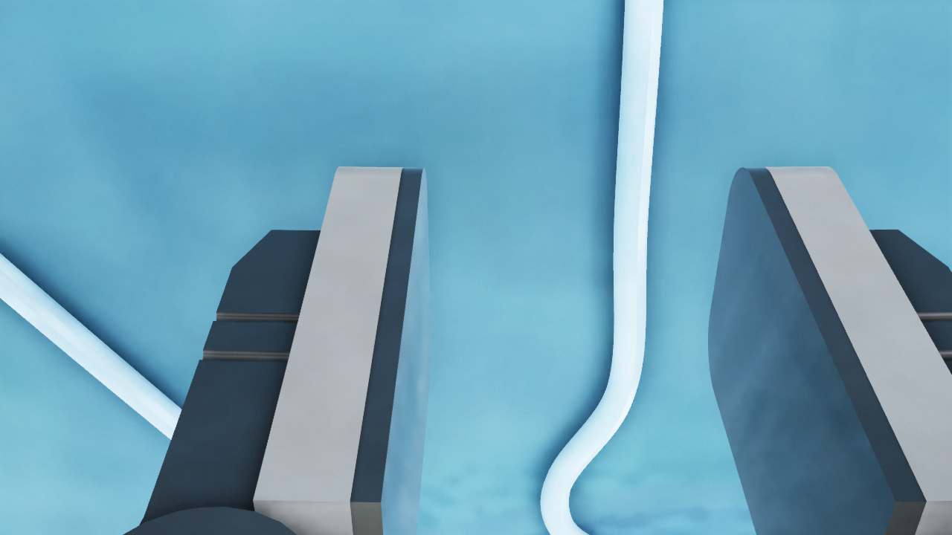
Input: How far is the fingertip position from the spot at (x=629, y=72)? Reply in plain English.
Output: My estimate: 1.3 in.
Input: Follow the gripper's pointing line: does it get within 1.4 in of the spot at (x=6, y=275)?
Output: nope
Input: Where is the spot at (x=630, y=251) left-right relative to the gripper fingers, and how far? Reply in plain English.
Output: Just about 0.3 in to the right.
Input: What is the projected distance from the fingertips to the spot at (x=6, y=275) along the approach direction? Reply in plain English.
Output: The spot at (x=6, y=275) is 1.2 in ahead.
